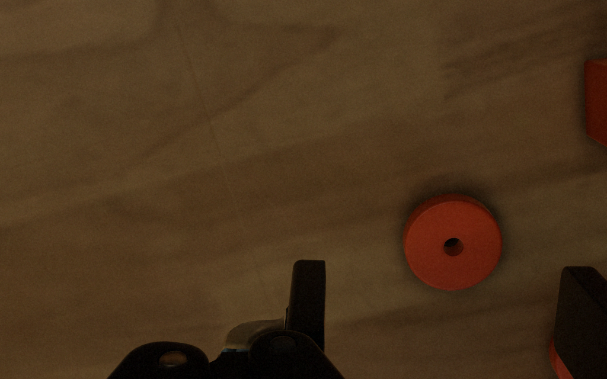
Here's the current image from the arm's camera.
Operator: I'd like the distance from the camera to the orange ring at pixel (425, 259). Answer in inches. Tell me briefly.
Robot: 10.5 inches or so.
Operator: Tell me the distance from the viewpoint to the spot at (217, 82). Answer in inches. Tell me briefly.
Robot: I'd say 10.3 inches.
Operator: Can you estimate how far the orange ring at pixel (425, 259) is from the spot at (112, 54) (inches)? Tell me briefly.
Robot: Roughly 5.5 inches in a straight line.
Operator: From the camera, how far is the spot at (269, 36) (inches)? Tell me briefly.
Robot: Roughly 10.1 inches.
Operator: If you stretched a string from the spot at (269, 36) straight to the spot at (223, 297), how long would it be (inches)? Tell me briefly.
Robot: Best guess: 4.2 inches.
